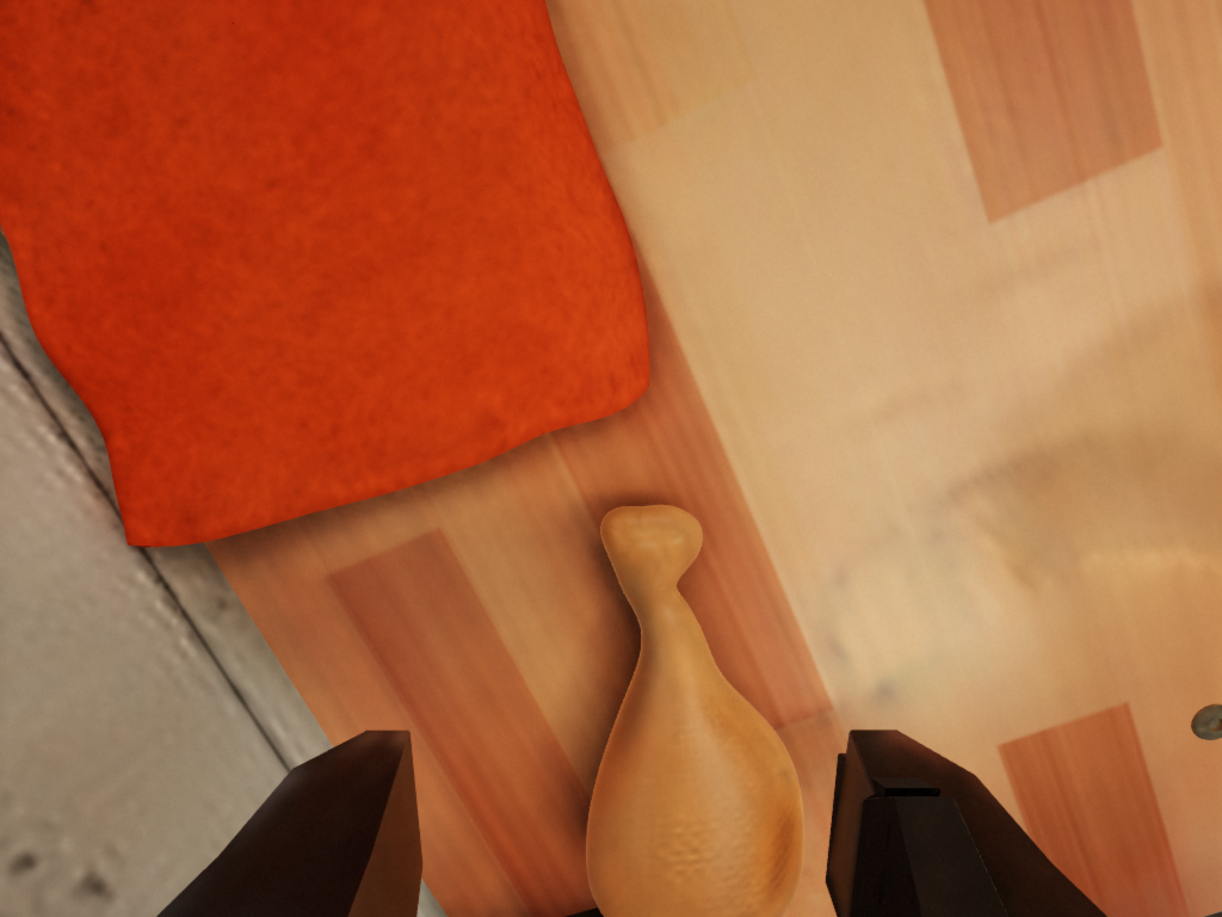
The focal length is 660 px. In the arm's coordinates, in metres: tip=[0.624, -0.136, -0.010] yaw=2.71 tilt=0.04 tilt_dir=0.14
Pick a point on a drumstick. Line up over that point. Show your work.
Drumstick: at (729, 817)
Where the gripper would land: (631, 587)
Gap right in the picture ≈ 0.018 m
Gap up in the picture ≈ -0.032 m
Picture right, in the arm's axes = (cos(yaw), sin(yaw)) = (cos(2.71), sin(2.71)) = (-0.908, 0.418)
Picture up, in the arm's axes = (-sin(yaw), cos(yaw)) = (-0.418, -0.908)
Move = gap right * picture right + gap up * picture up = 0.018 * (-0.908, 0.418) + (-0.032) * (-0.418, -0.908) = (-0.003, 0.037) m
Target = tip + move = (0.624, -0.136) + (-0.003, 0.037) = (0.621, -0.099) m
Distance to move = sqrt((-0.003)^2 + 0.037^2) = 0.037 m
Lined up before the move (within 0.02 m)? 0.037 >= 0.02, so no
